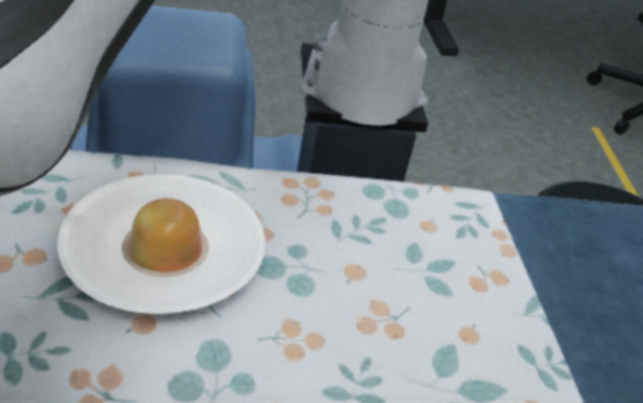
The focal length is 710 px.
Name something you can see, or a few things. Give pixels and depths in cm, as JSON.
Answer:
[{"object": "white round plate", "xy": [106, 274], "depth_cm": 69.6}, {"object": "amber jelly", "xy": [169, 228], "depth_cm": 69.1}]

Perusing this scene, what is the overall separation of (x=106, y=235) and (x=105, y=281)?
0.214ft

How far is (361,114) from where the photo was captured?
0.96 meters

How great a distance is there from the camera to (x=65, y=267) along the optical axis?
0.68 meters

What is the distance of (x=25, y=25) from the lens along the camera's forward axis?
1.073 ft

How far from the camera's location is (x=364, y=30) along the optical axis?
0.91 metres

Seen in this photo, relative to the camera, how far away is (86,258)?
0.71m

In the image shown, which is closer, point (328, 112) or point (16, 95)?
point (16, 95)

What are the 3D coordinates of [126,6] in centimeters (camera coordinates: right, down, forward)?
(-10.1, -10.1, 36.7)

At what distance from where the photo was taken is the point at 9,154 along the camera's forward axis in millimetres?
338

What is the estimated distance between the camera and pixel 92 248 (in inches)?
28.31

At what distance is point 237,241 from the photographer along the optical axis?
0.76 metres

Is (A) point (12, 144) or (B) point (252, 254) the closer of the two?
(A) point (12, 144)

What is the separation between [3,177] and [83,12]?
3.47 inches

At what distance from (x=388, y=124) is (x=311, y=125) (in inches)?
4.91

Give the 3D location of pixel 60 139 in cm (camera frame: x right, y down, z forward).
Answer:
(-13.1, -3.1, 36.2)

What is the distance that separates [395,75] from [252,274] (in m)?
0.38
